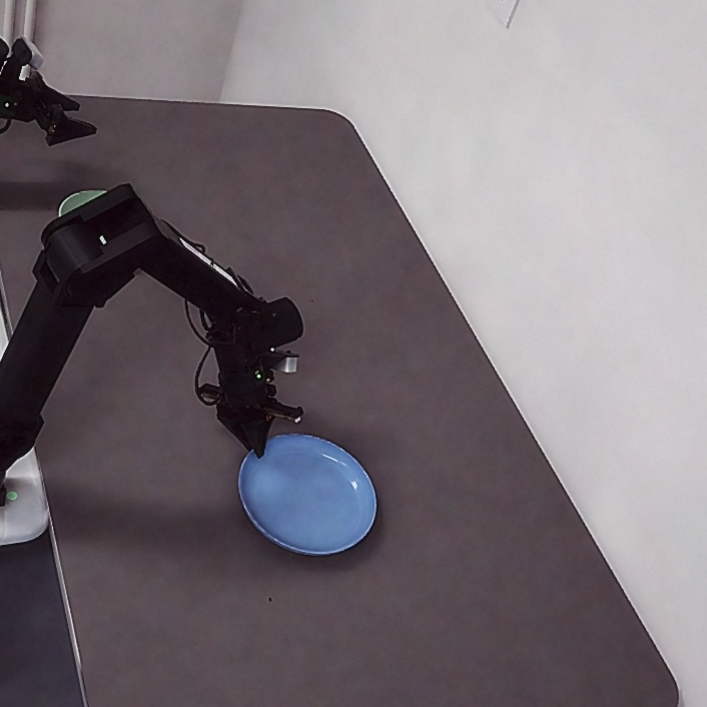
Is pixel 519,234 nearer to the camera than pixel 664,250, or the other way round?
pixel 664,250
Where along the depth axis is pixel 624,595, counting from the camera, in meters? Roughly is fine.
1.5
Pixel 592,560: less than 1 m from camera?
No
Estimate the camera's range to the blue plate at 304,487. Report lengths in meters. Roughly is fine.
1.5
How far is pixel 592,560 from the blue plate at 304,487, in meters? Roughly is fine.
0.4
Compare pixel 398,329 with pixel 263,96: which one is closer to the camera?
pixel 398,329
So how far away from us is pixel 13,139 in this picture, in meters? Roughly is fine.
1.9
